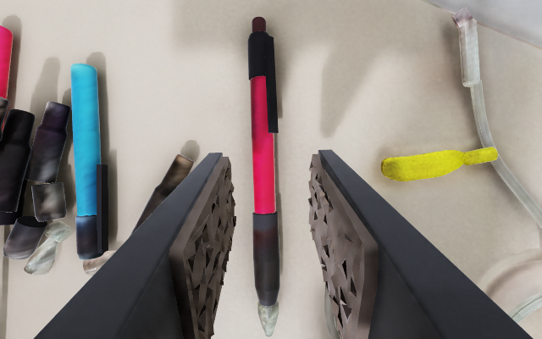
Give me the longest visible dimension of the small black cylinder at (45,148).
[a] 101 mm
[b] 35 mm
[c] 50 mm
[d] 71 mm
b
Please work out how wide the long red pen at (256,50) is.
12 mm.
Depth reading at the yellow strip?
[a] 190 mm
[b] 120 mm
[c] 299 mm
b
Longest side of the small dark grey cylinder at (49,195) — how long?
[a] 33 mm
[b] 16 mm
b
